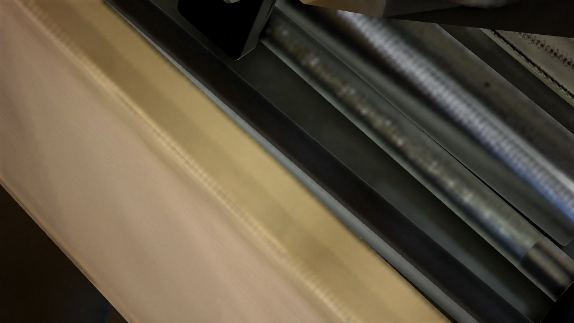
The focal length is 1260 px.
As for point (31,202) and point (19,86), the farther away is point (31,202).
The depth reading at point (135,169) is 23 centimetres.
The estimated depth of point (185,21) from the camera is 33 centimetres.
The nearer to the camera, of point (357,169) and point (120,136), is point (120,136).
